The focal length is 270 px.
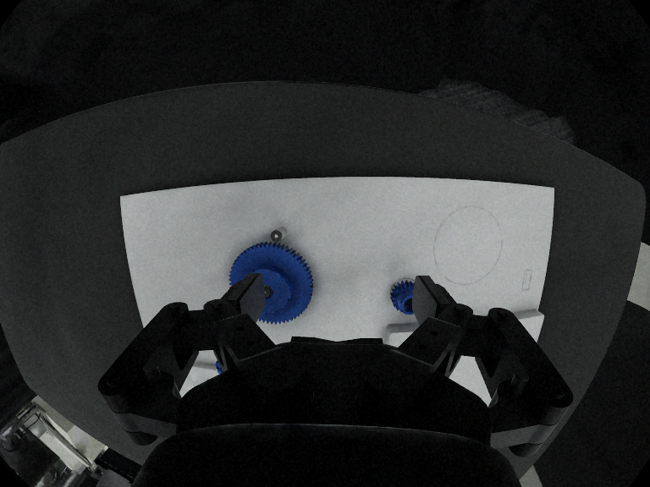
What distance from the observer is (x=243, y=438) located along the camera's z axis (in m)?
0.024

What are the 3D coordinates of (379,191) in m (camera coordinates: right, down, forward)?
(0.038, -0.036, 0.180)

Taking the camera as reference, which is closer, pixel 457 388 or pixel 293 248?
pixel 457 388

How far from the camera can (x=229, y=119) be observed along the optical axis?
0.180m

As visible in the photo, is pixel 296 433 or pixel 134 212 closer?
pixel 296 433

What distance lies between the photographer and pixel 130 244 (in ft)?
0.654

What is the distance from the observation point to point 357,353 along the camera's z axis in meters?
0.077

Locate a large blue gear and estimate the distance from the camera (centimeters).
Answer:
[297, 289], 18.7 centimeters

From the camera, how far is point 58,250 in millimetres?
215

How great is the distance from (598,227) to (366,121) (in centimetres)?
26.8

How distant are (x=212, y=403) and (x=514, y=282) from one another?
232mm

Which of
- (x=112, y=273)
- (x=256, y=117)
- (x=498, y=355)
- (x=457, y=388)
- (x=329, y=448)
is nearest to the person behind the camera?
(x=329, y=448)

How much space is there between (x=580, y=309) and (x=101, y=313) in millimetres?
542

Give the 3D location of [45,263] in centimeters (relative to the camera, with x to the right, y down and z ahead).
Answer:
(-38.1, 2.7, 22.2)

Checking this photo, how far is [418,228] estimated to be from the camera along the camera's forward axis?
0.603ft

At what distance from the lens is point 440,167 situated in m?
0.180

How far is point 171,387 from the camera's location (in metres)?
0.065

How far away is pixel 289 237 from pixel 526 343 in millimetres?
158
